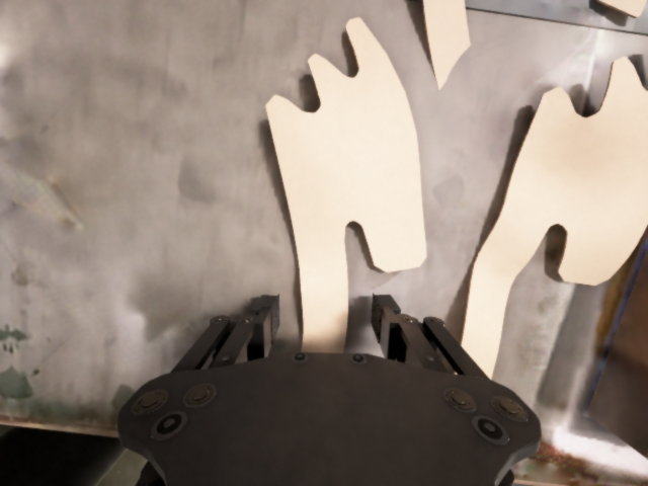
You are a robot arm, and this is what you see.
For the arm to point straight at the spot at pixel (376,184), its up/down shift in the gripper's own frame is 63 mm up.
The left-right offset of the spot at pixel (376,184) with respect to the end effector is 25 mm to the right.
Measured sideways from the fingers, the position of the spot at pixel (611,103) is 131 mm to the right.
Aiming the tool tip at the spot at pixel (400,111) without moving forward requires 37 mm to the right and 98 mm up.
